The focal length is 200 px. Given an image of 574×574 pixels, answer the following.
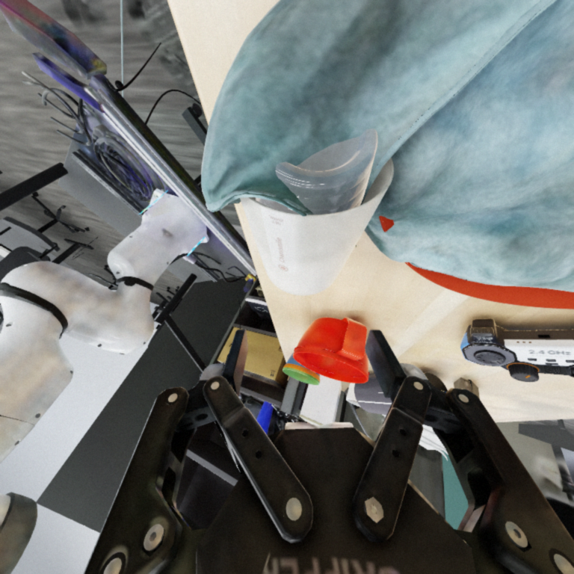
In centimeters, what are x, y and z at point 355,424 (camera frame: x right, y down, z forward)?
(34.1, 68.7, 101.5)

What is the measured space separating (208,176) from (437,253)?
0.18m

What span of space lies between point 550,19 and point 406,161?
5.8 cm

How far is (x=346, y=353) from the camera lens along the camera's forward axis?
0.30 m

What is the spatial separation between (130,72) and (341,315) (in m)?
1.67

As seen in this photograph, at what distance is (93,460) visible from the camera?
1109mm

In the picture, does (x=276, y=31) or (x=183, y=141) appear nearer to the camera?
(x=276, y=31)

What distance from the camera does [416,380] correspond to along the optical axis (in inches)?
4.06

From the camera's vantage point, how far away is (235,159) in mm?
93

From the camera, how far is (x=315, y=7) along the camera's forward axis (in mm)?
68

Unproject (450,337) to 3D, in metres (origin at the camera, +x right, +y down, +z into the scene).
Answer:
(0.244, 0.075, 0.304)

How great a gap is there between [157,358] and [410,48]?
5.642 feet

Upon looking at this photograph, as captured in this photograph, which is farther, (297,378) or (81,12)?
(81,12)

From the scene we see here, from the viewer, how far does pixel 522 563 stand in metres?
0.06

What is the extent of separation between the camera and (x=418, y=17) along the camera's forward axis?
2.78 inches

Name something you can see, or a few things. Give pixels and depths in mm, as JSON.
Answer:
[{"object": "red container", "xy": [346, 344], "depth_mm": 306}, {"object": "white cup", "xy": [291, 261], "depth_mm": 147}]

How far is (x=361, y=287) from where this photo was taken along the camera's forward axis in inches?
11.26

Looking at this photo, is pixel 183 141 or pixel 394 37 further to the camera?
pixel 183 141
